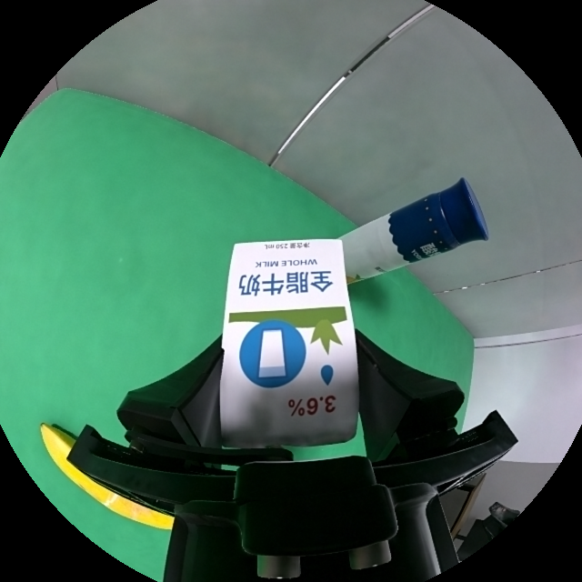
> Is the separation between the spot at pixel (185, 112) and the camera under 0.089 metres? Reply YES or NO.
NO
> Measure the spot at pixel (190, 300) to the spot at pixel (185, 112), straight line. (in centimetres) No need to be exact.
22
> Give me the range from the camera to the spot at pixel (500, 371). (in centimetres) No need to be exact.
48
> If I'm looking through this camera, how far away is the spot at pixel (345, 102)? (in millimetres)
141
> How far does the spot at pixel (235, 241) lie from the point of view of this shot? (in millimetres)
199
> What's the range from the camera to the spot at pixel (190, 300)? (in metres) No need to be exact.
0.17
